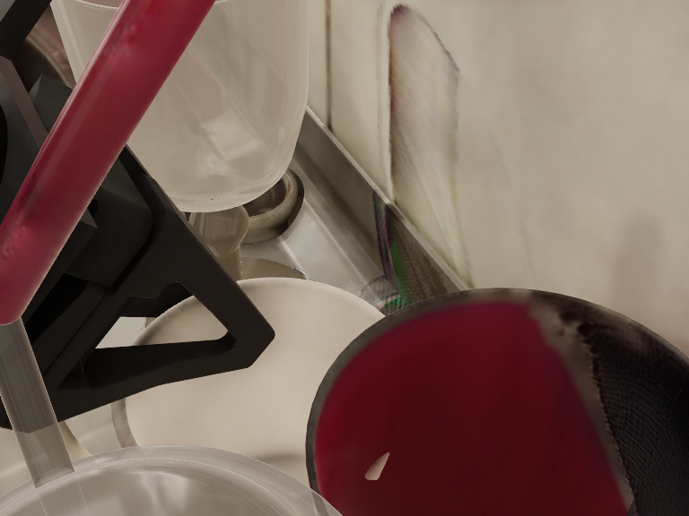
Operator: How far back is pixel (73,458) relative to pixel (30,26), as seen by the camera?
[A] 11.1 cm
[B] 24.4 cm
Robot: A
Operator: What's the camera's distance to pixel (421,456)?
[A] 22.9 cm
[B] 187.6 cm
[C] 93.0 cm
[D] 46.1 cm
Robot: A
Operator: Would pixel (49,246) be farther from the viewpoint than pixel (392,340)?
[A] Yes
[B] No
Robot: B
